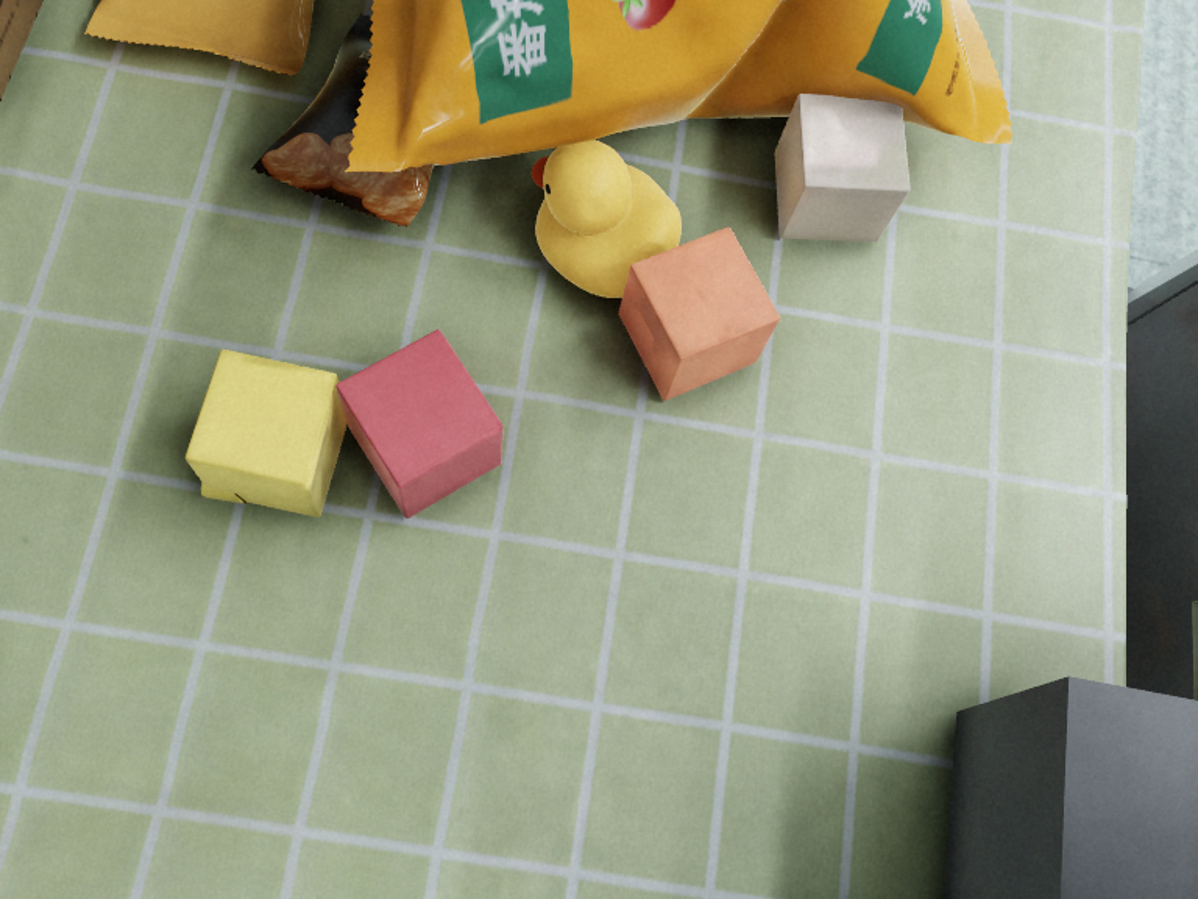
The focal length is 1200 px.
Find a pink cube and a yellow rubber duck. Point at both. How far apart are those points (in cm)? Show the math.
Pink cube: pixel (395, 412), depth ≈ 34.4 cm
Yellow rubber duck: pixel (581, 180), depth ≈ 36.7 cm
Gap in the image plane ≈ 8.9 cm
Depth gap = 36.7 − 34.4 = 2.3 cm
Distance = √(gap in the image plane² + depth gap²) = √(8.9² + 2.3²) = 9.2 cm
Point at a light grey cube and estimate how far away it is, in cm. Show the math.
Location: (864, 142)
Edges: (843, 96), (843, 239)
Size in pixels = 239 − 96 = 143 px
Real size ≈ 4.8 cm
Depth = focal length × real size ÷ size in pixels = 1200 × 4.8 ÷ 143 = 40.3 cm
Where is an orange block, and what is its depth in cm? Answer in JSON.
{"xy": [702, 281], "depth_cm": 36.7}
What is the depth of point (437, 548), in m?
0.369
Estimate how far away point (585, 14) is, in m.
0.341
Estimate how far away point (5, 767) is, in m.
0.336
